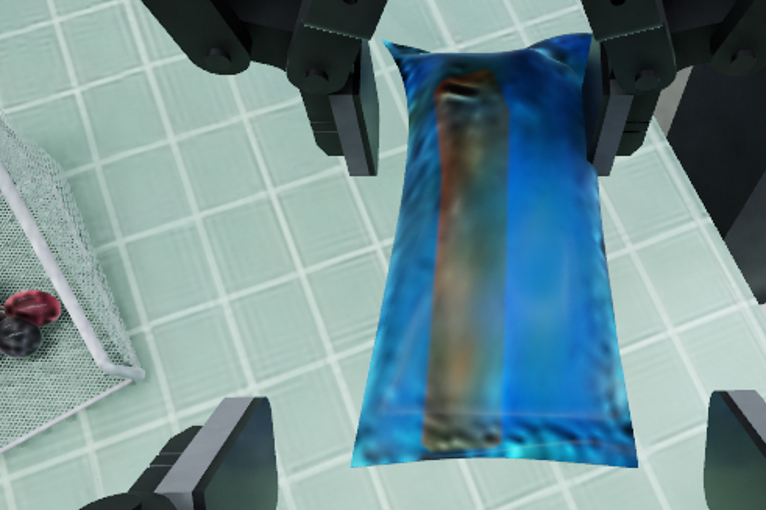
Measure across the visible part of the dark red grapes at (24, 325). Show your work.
True size ≈ 3.1 cm
Edges: (24, 290), (24, 357)
Apparent size = 357 − 290 = 67 px
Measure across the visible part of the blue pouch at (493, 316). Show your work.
True size ≈ 9.8 cm
Edges: (493, 53), (493, 458)
Apparent size = 458 − 53 = 405 px
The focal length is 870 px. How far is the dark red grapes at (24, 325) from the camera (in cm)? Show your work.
Distance from the camera = focal length × true size ÷ apparent size = 870 × 3.1 ÷ 67 = 40.3 cm
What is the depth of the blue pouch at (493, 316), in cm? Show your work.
Distance from the camera = focal length × true size ÷ apparent size = 870 × 9.8 ÷ 405 = 21.1 cm
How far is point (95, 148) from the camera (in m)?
0.450
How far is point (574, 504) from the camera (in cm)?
39.3
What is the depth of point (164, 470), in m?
0.130
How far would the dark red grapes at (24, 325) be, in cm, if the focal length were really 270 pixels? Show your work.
Distance from the camera = focal length × true size ÷ apparent size = 270 × 3.1 ÷ 67 = 12.5 cm
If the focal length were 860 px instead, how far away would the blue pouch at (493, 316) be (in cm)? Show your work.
Distance from the camera = focal length × true size ÷ apparent size = 860 × 9.8 ÷ 405 = 20.8 cm
